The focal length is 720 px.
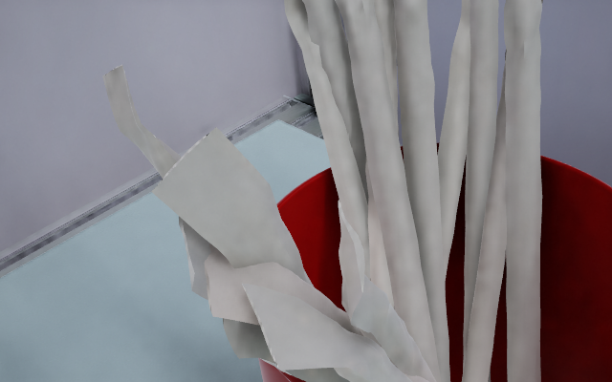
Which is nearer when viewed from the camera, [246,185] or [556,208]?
[246,185]

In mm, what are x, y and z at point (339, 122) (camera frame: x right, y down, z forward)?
(10, -20, 210)

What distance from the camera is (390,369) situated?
12.3cm

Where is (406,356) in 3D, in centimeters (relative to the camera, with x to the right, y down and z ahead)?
(1.9, 3.1, 13.4)

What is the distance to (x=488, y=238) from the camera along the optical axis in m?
0.214

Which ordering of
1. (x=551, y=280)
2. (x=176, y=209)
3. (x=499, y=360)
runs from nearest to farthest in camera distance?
(x=176, y=209)
(x=551, y=280)
(x=499, y=360)

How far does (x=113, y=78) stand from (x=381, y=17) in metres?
0.079

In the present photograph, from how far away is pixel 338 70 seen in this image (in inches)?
8.12

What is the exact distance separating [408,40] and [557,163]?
0.183 feet

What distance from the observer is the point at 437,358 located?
22.2cm

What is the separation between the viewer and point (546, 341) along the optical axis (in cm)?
24.7

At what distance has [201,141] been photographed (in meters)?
0.098

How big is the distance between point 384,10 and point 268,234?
0.118 meters

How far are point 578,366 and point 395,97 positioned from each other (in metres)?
0.109

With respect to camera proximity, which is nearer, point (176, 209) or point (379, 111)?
point (176, 209)

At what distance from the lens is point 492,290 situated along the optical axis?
21.5 cm

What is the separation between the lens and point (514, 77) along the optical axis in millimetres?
203

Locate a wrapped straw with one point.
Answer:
[393,179]
